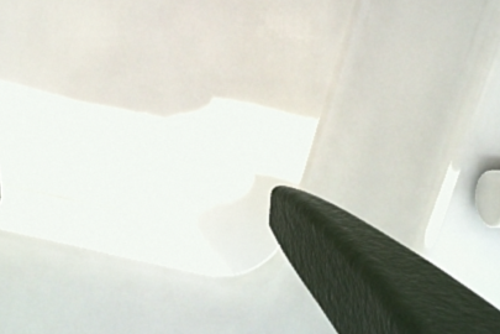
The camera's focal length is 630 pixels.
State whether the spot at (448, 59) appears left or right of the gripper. Right.
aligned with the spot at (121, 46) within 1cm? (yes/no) No.
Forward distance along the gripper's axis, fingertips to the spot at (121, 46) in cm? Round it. Roughly 28cm.
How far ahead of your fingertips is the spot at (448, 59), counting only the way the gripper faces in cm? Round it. Roughly 17cm.
